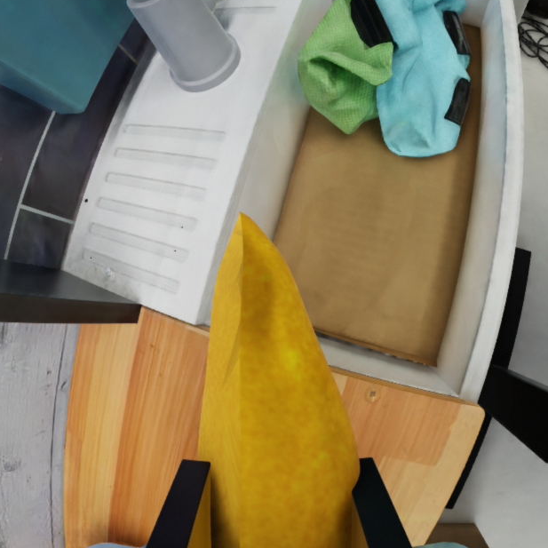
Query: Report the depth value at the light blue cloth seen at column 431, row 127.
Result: 8.7 in.
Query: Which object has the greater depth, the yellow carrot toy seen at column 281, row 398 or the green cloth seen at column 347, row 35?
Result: The green cloth.
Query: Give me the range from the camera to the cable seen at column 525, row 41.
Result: 24.5 in.
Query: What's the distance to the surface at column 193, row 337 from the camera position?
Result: 7.1 in.
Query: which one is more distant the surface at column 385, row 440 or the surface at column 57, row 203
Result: The surface at column 57, row 203.
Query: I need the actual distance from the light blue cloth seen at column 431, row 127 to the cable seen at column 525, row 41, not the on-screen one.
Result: 35.8 in.
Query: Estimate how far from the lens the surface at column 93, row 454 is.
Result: 7.6 in.
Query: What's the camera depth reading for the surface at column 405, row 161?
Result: 9.5 in.
